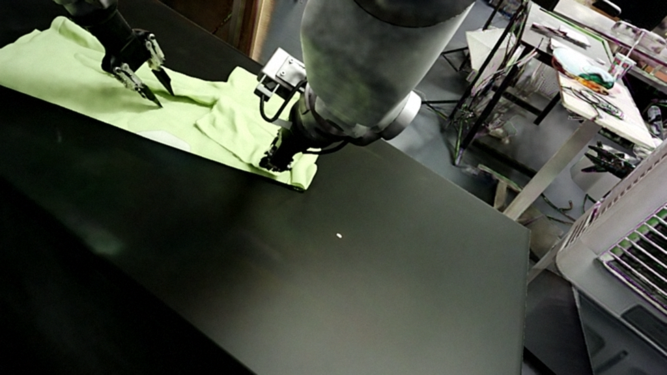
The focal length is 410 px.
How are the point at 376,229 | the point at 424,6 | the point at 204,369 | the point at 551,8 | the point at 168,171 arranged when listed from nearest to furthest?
the point at 424,6 → the point at 204,369 → the point at 168,171 → the point at 376,229 → the point at 551,8

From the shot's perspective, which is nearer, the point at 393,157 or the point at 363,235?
the point at 363,235

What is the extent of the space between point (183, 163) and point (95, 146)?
0.130 meters

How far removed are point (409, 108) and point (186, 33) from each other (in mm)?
753

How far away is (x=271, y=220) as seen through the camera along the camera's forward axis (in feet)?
2.107

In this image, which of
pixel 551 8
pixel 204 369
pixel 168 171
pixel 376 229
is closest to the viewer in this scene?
pixel 204 369

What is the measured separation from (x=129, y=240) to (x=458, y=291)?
49.8 centimetres

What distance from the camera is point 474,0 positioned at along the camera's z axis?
15.6cm

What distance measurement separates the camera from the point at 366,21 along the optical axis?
18.1 cm

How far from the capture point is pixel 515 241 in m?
0.811

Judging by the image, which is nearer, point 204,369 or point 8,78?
point 204,369

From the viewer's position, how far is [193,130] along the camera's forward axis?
2.342 ft

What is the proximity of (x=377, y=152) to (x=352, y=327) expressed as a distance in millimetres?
418

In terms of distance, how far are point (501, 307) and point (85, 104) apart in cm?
76.0

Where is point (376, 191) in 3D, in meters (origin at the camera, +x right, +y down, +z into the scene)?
(0.082, 0.007, 0.780)

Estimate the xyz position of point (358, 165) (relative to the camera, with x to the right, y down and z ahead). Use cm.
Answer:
(5.0, -4.4, 81.8)

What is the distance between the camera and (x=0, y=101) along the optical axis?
63.3 centimetres

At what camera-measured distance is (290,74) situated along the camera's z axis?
0.449 m

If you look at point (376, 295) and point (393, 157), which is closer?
point (376, 295)

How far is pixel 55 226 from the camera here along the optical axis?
527mm

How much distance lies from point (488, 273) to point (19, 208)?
2.379ft

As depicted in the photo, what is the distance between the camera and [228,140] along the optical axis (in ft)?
2.356

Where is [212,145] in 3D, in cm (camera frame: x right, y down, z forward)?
(-20.6, -7.2, 70.1)
